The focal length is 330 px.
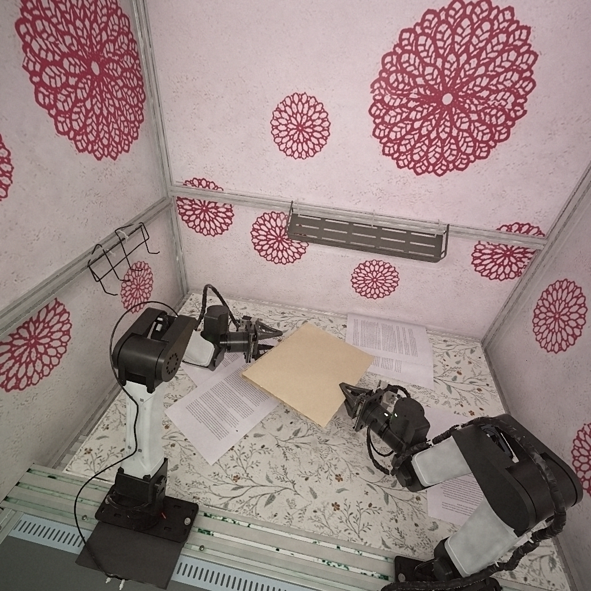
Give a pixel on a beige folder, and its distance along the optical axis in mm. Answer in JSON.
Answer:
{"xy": [307, 362], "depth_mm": 860}

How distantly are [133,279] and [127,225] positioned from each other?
0.610ft

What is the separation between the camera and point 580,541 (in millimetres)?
717

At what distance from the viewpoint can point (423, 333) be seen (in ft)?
3.979

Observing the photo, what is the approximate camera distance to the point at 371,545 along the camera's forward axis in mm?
686

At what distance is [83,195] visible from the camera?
0.766 metres

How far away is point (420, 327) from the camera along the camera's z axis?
124.1 centimetres

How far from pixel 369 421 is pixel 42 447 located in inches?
30.60

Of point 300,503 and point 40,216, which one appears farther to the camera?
point 300,503

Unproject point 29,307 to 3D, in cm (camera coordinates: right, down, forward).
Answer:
(-53.2, 2.5, 65.2)

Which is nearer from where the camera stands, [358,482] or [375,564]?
[375,564]

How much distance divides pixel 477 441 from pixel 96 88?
3.346 ft

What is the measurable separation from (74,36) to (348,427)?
3.606 feet

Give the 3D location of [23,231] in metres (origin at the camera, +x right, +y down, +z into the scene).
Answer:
(-0.532, -0.126, 0.637)

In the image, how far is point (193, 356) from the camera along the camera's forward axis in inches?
27.23

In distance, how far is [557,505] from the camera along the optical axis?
351 mm

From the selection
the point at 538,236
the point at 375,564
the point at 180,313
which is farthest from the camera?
the point at 180,313

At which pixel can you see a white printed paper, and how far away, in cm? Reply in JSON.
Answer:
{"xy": [417, 371], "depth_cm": 106.5}

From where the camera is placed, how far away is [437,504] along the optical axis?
29.79 inches
